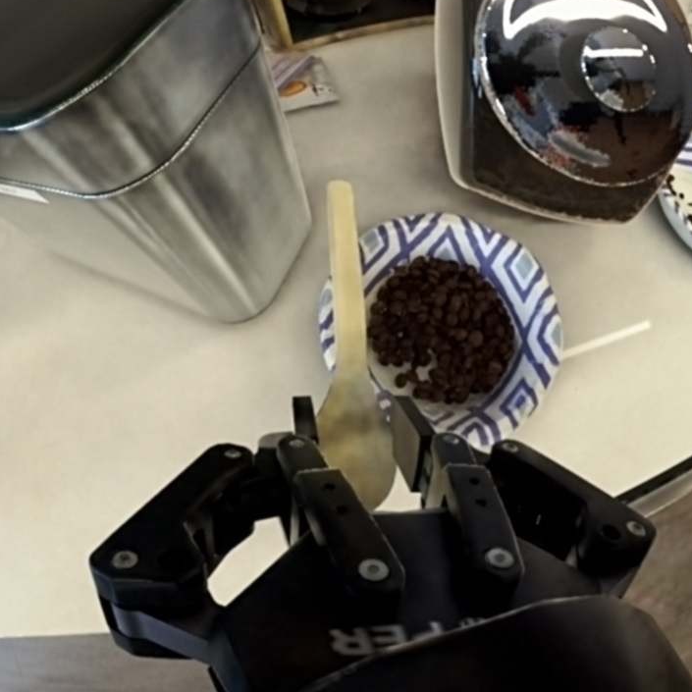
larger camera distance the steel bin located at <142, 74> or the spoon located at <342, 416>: The spoon.
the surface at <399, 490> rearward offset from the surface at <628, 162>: 74mm.
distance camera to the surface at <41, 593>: 248mm.
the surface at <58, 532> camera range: 263mm.
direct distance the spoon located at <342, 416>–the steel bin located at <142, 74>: 143mm.
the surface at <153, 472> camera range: 276mm.
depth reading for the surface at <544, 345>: 256mm.
